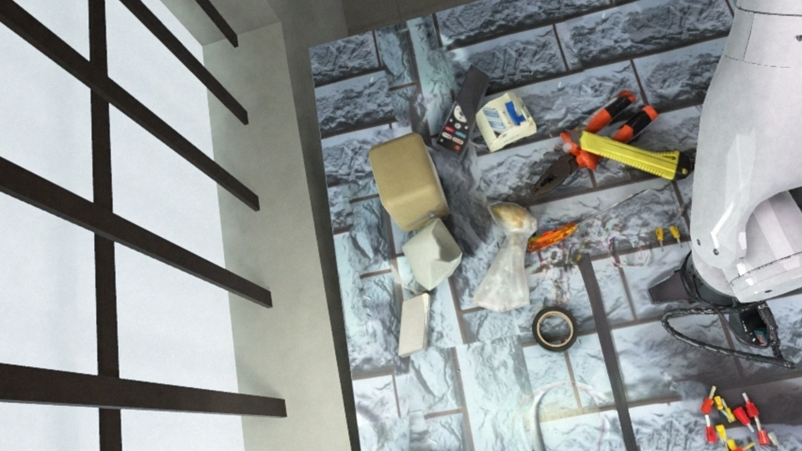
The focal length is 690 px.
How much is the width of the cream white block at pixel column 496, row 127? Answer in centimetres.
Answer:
7.2 cm
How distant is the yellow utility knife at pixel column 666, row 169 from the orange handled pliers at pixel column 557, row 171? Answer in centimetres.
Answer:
14.1 cm
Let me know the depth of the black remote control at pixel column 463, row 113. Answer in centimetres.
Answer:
100.0 cm
